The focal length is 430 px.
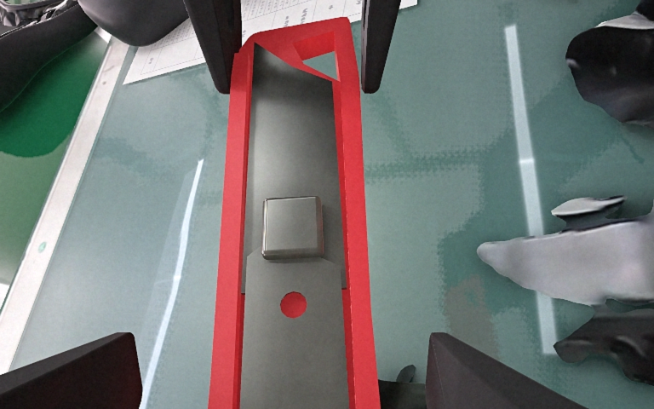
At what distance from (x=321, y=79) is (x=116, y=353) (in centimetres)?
7.4

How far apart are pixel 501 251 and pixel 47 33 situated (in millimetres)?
584

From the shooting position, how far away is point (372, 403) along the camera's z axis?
70 mm

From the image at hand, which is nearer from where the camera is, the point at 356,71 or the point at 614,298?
the point at 356,71

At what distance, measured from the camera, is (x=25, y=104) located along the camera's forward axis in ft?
1.825

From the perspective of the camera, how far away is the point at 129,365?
0.245 ft

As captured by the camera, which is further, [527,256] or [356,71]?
[527,256]

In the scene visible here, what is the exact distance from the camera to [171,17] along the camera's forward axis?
1.369 ft

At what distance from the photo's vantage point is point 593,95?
20.9 centimetres

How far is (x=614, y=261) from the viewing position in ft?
0.568

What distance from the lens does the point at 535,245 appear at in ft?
0.625

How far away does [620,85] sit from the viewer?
20.6 cm

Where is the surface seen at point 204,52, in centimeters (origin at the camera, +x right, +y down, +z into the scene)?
(-2.8, -3.5, 9.9)

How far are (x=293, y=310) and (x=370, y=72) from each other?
0.188 feet

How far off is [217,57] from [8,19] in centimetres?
64.5

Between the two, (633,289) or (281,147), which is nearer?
(281,147)

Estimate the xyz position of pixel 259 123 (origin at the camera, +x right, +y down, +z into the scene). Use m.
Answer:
(-0.016, -0.019, 0.101)
